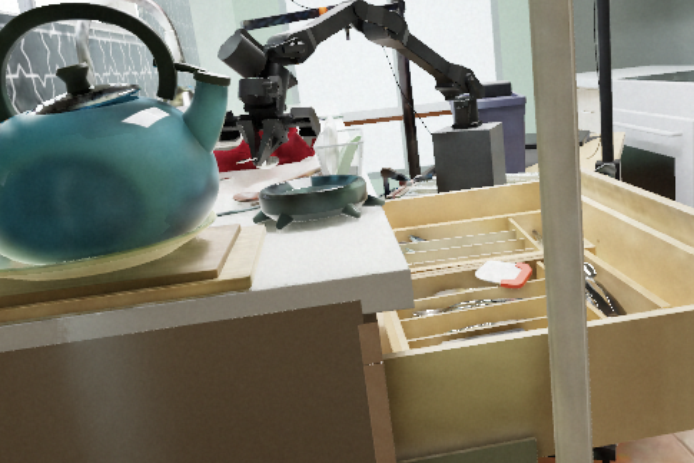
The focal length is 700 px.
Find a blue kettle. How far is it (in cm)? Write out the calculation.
Pixel: (136, 154)
Edges: (89, 257), (113, 7)
Span in pixels = sqrt((113 - 89)^2 + (257 - 7)^2) = 251 px
Actual span: about 21.5 cm
Distance = focal length * actual span / span in pixels = 700 * 21.5 / 251 = 60.0 cm
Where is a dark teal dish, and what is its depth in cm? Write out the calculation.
Pixel: (338, 192)
Edges: (260, 208), (367, 191)
Span in pixels = sqrt((367 - 260)^2 + (208 - 191)^2) = 108 px
Actual span: about 12.5 cm
Distance = focal length * actual span / span in pixels = 700 * 12.5 / 108 = 81.0 cm
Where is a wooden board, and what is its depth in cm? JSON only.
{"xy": [241, 260], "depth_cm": 63.3}
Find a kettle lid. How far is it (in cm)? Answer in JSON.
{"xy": [93, 95], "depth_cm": 58.3}
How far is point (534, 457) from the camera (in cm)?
68.2
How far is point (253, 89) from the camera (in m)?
1.160
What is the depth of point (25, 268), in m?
0.550
